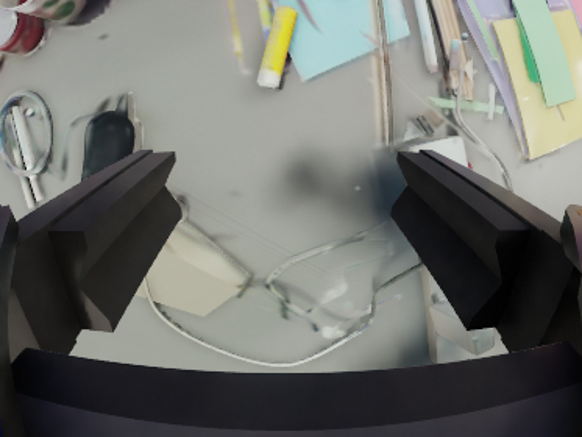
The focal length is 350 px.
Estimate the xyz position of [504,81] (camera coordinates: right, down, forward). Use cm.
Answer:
(21.9, -13.8, 29.1)

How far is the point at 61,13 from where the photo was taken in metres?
0.23

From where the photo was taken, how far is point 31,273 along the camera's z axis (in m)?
0.04

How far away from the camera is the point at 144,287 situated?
0.32 m

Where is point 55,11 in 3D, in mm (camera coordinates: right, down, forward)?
(-204, -188, 221)

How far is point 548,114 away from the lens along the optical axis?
29.4cm

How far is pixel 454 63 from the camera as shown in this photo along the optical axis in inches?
9.62

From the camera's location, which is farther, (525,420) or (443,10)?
(443,10)

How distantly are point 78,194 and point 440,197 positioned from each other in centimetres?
7.7

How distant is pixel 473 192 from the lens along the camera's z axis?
0.07 metres

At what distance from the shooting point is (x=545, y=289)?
0.05m

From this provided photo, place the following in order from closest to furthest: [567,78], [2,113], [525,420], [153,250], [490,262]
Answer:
[525,420] < [490,262] < [153,250] < [2,113] < [567,78]

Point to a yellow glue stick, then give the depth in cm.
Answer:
(284,13), 25.5 cm

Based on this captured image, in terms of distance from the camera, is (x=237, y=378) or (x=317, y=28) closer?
(x=237, y=378)

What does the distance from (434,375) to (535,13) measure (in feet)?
1.37

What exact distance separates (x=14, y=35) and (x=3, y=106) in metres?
0.08

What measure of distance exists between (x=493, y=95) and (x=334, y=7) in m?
0.18

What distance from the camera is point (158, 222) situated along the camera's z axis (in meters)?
0.09
